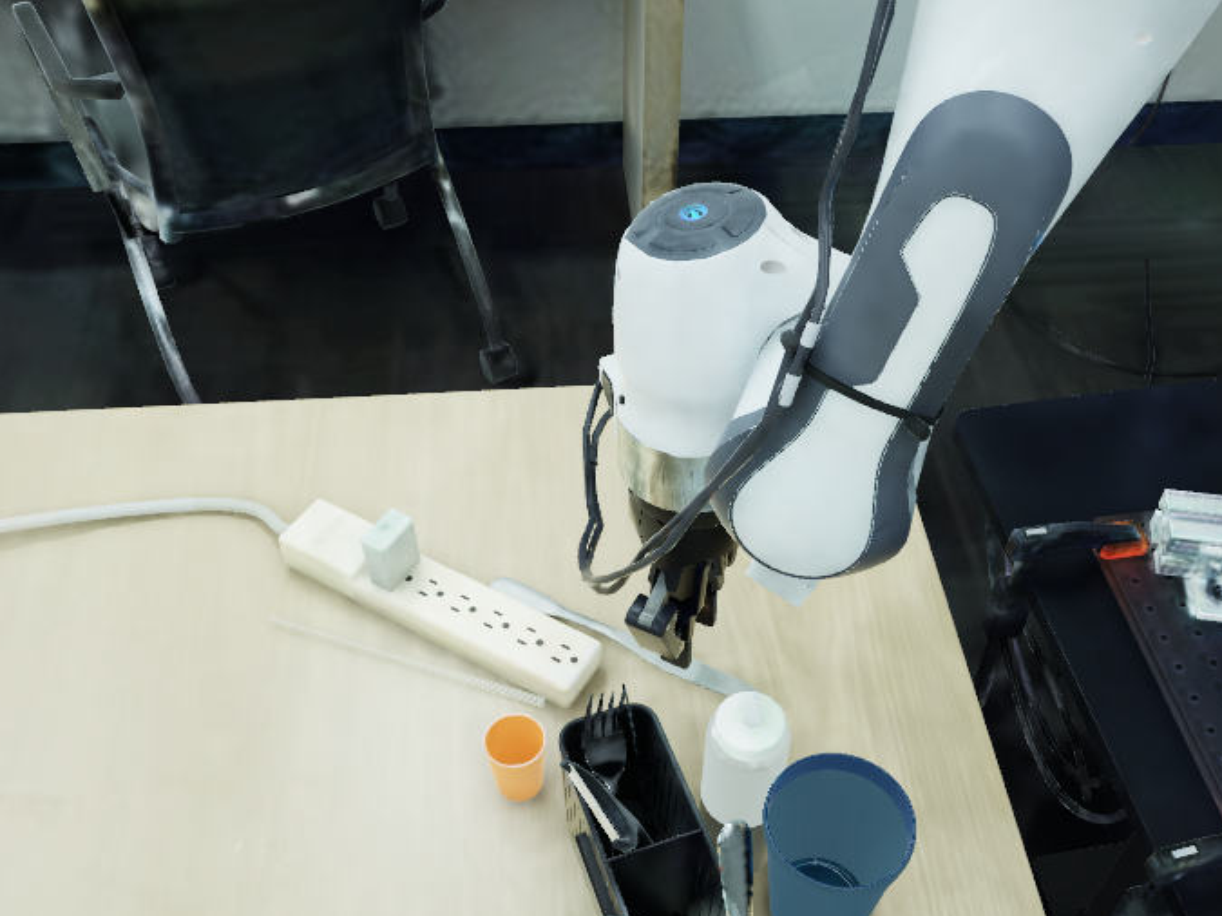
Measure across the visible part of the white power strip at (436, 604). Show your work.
Physical size ≈ 5.2 cm
Endpoints: (421, 635), (454, 572)
Size in pixels = √((454 − 421)² + (635 − 572)²) = 71 px
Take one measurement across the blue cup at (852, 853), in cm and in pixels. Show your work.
Physical size ≈ 7.9 cm
Endpoints: (767, 853), (911, 853)
Size in pixels = 911 − 767 = 144 px
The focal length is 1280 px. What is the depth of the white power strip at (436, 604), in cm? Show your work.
Distance from the camera = focal length × physical size / size in pixels = 1280 × 5.2 / 71 = 93.7 cm
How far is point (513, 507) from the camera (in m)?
1.029
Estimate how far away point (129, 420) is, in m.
1.085
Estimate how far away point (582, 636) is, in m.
0.913
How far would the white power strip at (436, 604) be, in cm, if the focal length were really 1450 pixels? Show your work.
Distance from the camera = focal length × physical size / size in pixels = 1450 × 5.2 / 71 = 106.2 cm
